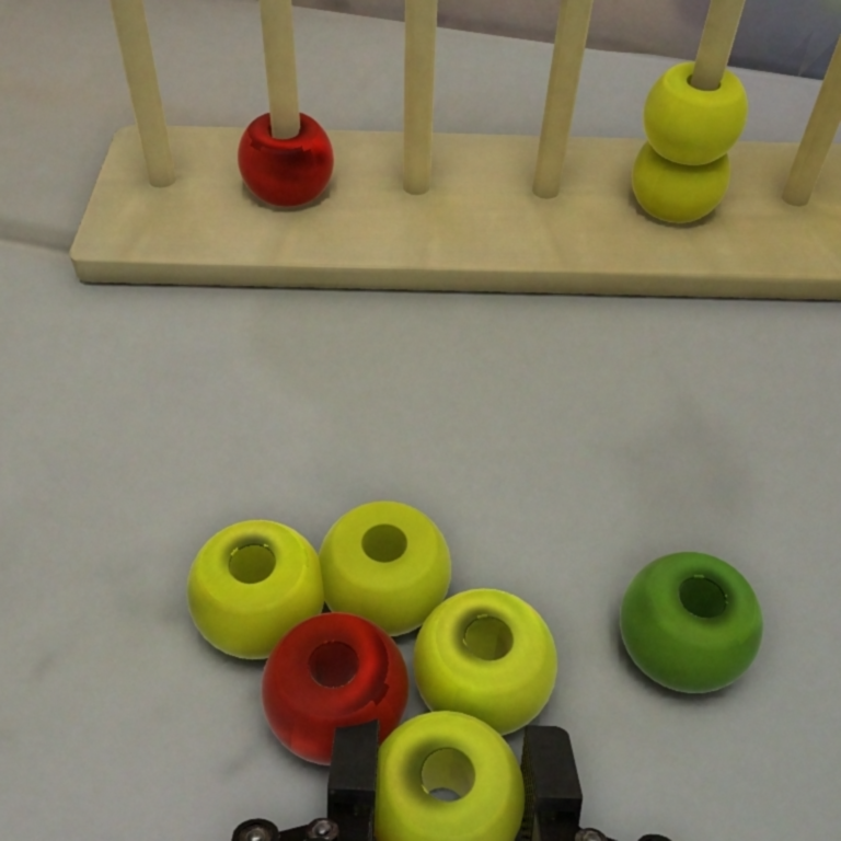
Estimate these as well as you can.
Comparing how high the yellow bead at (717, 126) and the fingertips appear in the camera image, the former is higher.
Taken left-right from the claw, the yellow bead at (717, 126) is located 7 cm right.
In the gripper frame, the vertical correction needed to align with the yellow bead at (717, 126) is 10 cm up.
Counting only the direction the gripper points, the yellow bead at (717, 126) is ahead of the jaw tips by 13 cm.
